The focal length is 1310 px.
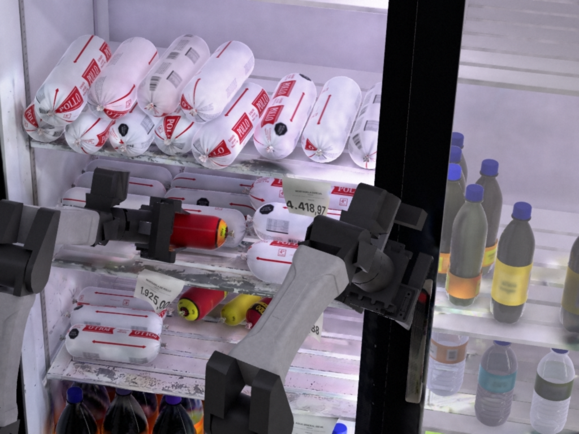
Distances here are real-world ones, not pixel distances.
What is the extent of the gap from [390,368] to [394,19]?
1.951 ft

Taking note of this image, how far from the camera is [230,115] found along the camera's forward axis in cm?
219.5

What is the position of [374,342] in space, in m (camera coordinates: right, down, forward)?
(0.143, 0.213, 2.218)

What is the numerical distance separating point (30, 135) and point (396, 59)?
66.0 cm

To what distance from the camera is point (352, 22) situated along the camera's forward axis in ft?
8.357

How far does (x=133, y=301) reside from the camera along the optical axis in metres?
2.592

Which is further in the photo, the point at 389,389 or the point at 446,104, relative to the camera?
the point at 389,389

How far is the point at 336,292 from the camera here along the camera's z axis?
1.620 m

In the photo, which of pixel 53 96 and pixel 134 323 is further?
pixel 134 323

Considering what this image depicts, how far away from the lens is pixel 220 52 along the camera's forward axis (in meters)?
2.285

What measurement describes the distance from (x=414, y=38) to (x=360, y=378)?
2.143 feet

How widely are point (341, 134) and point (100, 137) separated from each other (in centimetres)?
40.0

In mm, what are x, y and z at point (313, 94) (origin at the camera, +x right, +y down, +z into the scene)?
(43, -218, 2332)

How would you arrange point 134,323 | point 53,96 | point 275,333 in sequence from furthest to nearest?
1. point 134,323
2. point 53,96
3. point 275,333

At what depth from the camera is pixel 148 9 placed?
8.575 feet

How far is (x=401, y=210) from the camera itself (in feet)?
5.788

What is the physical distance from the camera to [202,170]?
2.572 meters
